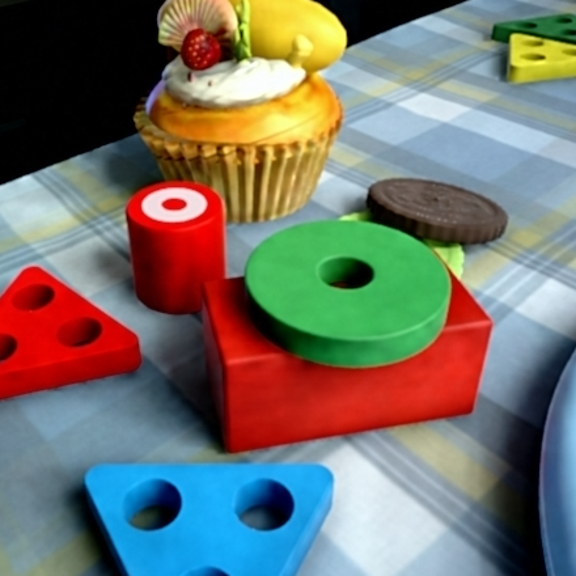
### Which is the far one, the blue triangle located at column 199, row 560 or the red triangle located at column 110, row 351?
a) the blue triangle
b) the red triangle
b

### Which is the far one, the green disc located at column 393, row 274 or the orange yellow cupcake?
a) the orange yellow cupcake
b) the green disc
a

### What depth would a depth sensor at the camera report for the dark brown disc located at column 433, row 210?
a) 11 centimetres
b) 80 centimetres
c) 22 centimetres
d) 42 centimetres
c

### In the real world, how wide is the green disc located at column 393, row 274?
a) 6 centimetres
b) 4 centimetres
b

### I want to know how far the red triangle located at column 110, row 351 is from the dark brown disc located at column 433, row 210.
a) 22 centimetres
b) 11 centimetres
b

